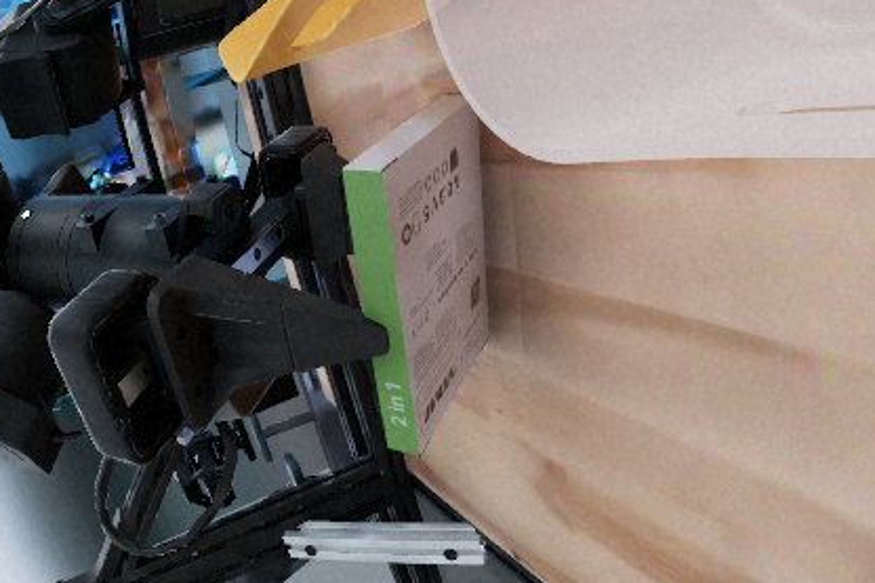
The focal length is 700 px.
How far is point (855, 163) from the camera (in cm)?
13.6
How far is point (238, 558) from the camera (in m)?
0.460
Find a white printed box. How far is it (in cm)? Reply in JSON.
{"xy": [415, 184], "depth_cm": 21.6}
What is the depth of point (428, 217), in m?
0.231
